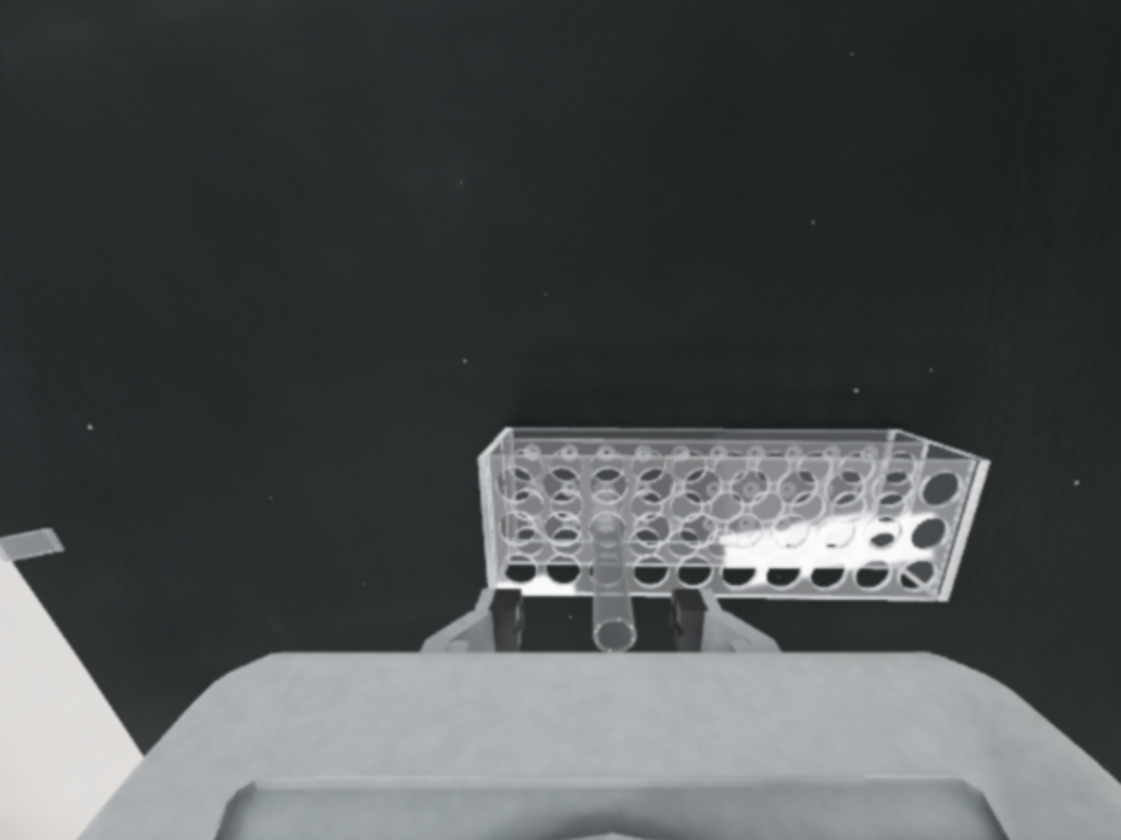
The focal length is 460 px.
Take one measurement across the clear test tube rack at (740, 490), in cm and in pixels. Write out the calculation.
Real size ~ 25.3 cm
Edges: (482, 508), (973, 516)
Apparent size = sqrt((973 - 482)**2 + (516 - 508)**2) = 491 px
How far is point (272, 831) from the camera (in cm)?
8.4
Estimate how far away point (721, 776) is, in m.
0.091
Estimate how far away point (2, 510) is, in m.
0.328
